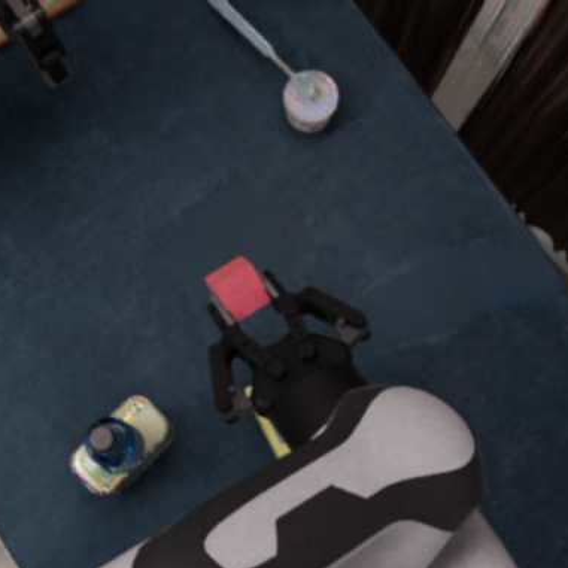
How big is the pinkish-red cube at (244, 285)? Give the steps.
Actual size ≈ 3.5 cm
Edges: (220, 300), (259, 276)
Size in pixels = √((259 − 220)² + (300 − 276)²) = 46 px
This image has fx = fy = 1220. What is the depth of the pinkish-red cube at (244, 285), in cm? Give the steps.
Depth = focal length × actual size ÷ size in pixels = 1220 × 3.5 ÷ 46 = 92.8 cm
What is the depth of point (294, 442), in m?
0.872
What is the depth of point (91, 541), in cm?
116.6
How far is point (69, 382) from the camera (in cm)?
119.1
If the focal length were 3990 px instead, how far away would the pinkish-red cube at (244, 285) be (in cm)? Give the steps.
Depth = focal length × actual size ÷ size in pixels = 3990 × 3.5 ÷ 46 = 303.6 cm
